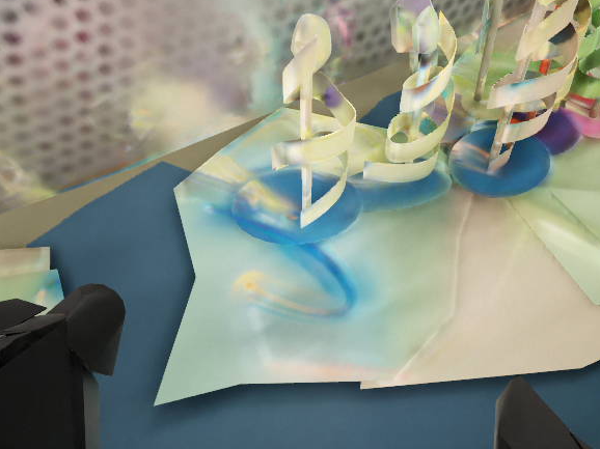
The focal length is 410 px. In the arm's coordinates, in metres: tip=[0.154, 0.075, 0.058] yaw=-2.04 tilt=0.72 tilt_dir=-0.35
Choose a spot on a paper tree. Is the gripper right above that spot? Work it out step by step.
Paper tree: at (485, 168)
Where the gripper would land: (343, 448)
Gap right in the image ≈ 0.081 m
Gap up in the image ≈ 0.128 m
Image right, in the arm's axes = (cos(yaw), sin(yaw)) = (cos(-2.04), sin(-2.04)) = (-0.452, -0.892)
Image up, in the arm's axes = (-sin(yaw), cos(yaw)) = (0.892, -0.452)
Move = gap right * image right + gap up * image up = 0.081 * (-0.452, -0.892) + 0.128 * (0.892, -0.452) = (0.078, -0.130) m
Target = tip + move = (0.154, 0.075) + (0.078, -0.130) = (0.232, -0.055) m
Length of the move = sqrt(0.078^2 + (-0.130)^2) = 0.152 m
Lined up (within 0.02 m)? 0.152 >= 0.02, so no
